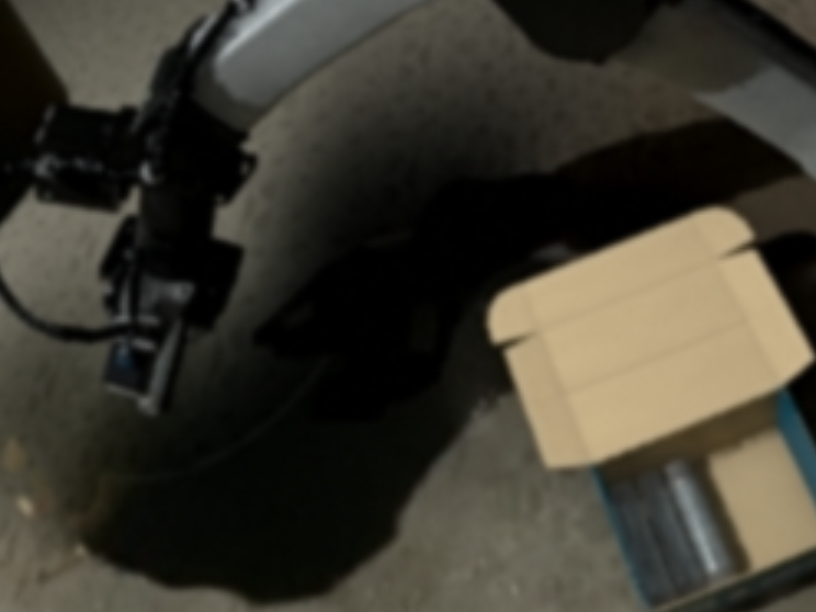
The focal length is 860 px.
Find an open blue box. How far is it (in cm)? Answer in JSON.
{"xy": [679, 383], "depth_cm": 56.2}
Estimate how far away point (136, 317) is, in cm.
54.7
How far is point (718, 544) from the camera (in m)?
0.548
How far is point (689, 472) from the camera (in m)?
0.577
